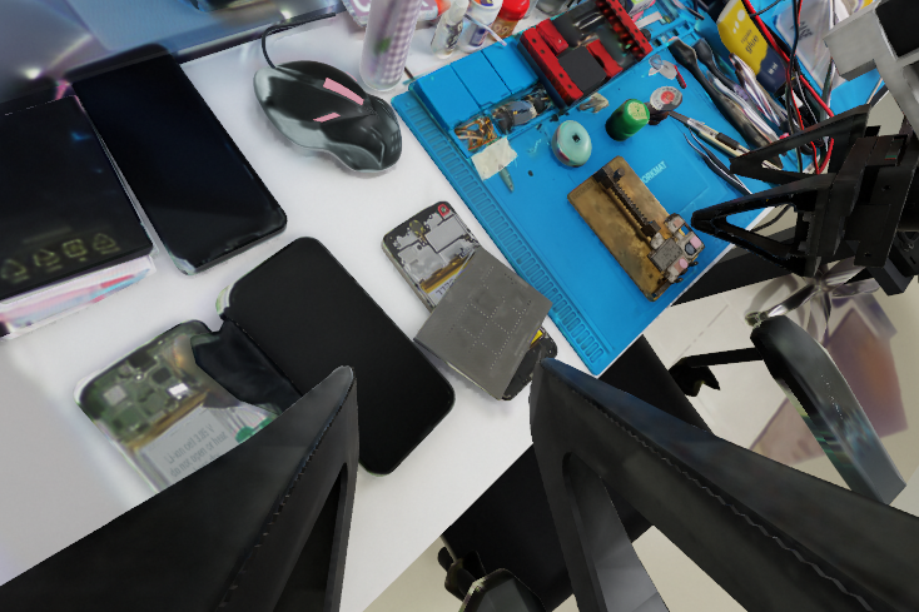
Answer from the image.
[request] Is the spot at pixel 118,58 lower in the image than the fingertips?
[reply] No.
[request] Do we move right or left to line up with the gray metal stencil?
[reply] Right.
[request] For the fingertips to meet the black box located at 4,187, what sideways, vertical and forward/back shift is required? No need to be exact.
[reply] Left 10 in, up 0 in, forward 7 in.
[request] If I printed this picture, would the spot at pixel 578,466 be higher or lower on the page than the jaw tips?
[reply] Lower.
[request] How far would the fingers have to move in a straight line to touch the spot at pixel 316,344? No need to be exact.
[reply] 7 in.
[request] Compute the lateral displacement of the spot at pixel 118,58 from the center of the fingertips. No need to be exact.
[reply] Left 8 in.
